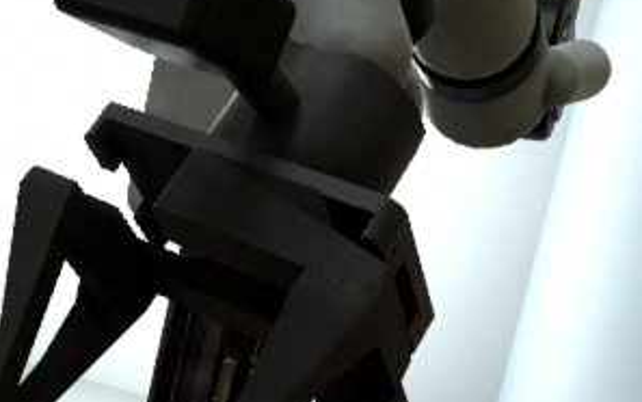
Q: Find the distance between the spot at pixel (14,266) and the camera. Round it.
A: approximately 12 inches
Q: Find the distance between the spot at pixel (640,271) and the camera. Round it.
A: approximately 60 inches
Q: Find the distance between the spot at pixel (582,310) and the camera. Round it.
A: approximately 76 inches
